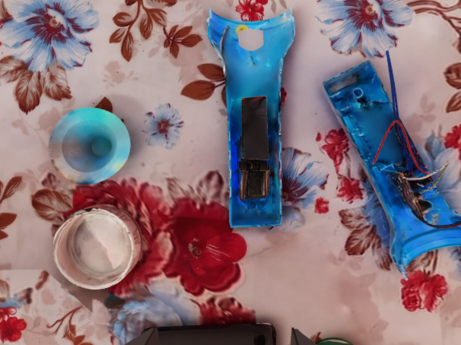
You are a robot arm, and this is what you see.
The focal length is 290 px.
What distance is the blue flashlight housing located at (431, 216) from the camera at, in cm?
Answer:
22
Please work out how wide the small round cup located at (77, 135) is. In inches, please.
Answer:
2
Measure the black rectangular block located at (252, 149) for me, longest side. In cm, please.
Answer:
4
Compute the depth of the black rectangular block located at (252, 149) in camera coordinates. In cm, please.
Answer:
19
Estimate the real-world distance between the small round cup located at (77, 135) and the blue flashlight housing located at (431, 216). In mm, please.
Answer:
271
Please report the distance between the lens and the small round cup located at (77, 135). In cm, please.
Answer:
21
